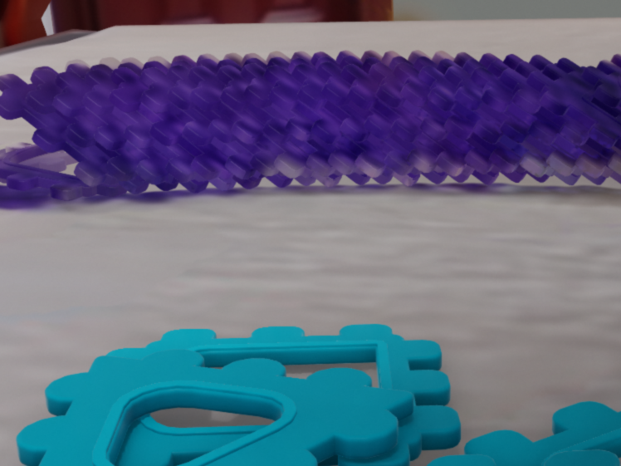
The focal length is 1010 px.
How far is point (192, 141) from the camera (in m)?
0.28
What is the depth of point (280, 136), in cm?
27.7
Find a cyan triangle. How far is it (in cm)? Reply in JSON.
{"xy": [330, 400], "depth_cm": 13.8}
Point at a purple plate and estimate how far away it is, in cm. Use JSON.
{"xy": [76, 93], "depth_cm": 28.3}
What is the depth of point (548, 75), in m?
0.29
